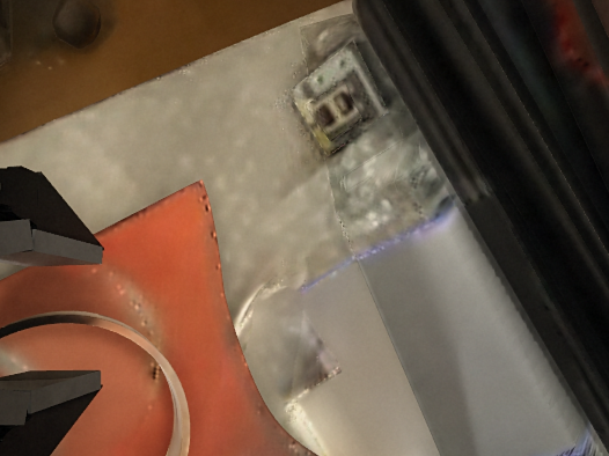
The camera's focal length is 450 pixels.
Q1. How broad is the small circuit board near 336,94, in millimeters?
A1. 42 mm

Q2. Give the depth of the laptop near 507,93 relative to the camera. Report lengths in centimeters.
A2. 18.5 cm

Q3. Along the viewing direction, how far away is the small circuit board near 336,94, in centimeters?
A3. 24.1 cm

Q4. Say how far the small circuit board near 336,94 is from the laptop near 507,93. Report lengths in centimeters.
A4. 8.8 cm

